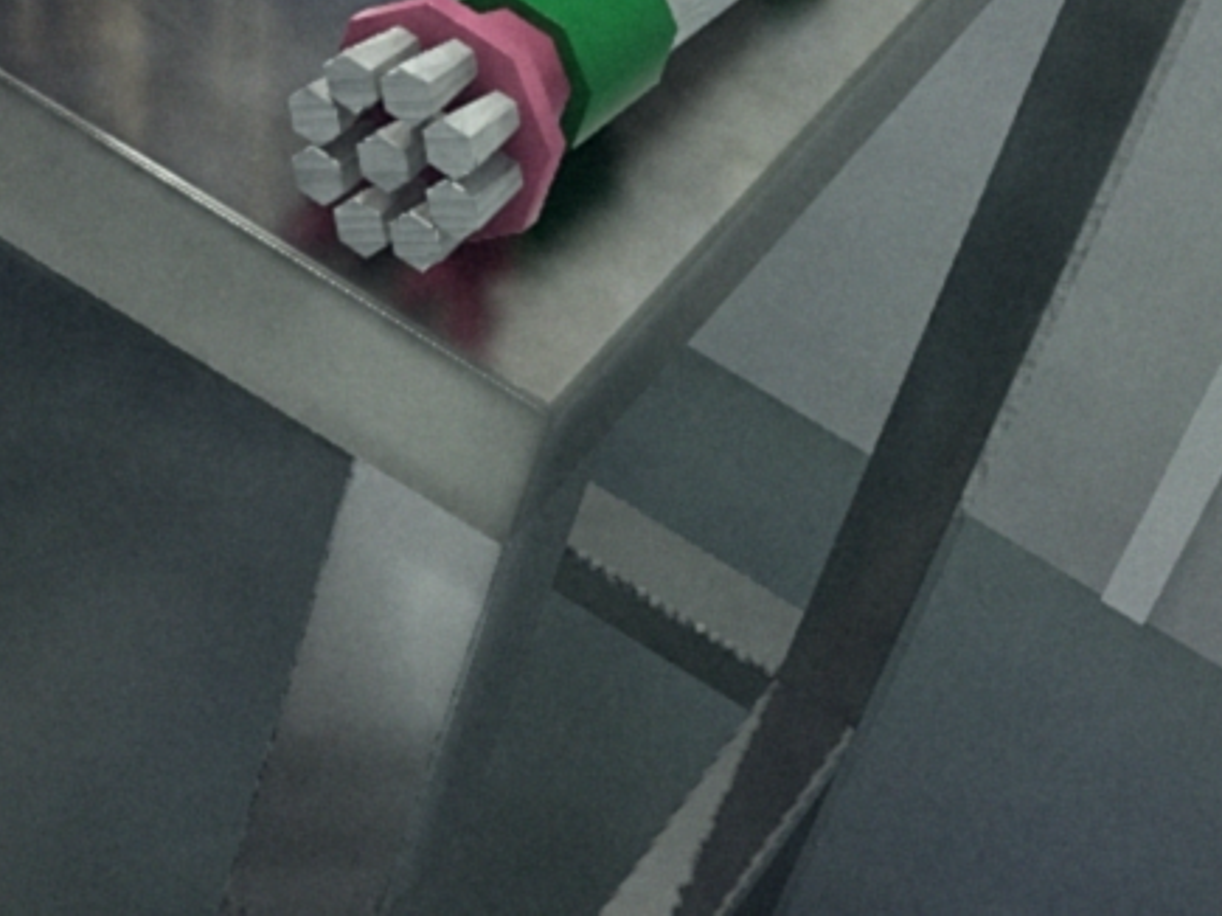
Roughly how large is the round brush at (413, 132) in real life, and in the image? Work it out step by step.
True size: about 5.0 cm
Edges: (295, 178), (564, 75)
Apparent size = sqrt((564 - 295)^2 + (178 - 75)^2) = 288 px
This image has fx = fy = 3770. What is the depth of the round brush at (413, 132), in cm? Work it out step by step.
Distance from the camera = focal length * true size / apparent size = 3770 * 5.0 / 288 = 65.5 cm
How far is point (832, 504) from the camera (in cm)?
168.1
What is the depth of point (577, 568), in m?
1.40
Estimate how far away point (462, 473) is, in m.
0.67
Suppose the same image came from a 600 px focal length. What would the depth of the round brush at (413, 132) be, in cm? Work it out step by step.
Distance from the camera = focal length * true size / apparent size = 600 * 5.0 / 288 = 10.4 cm
